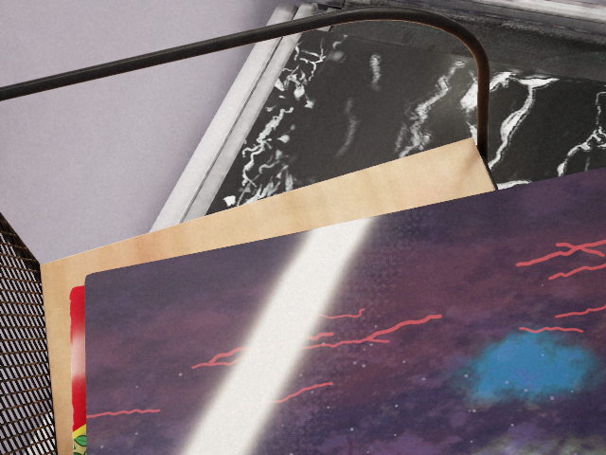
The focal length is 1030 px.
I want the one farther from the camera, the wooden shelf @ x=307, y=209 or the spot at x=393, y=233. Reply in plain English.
The wooden shelf @ x=307, y=209, it's more distant.

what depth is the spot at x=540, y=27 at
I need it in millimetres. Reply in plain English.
Close to 609 millimetres.

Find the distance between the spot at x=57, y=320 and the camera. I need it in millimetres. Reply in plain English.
Estimated at 335 millimetres.

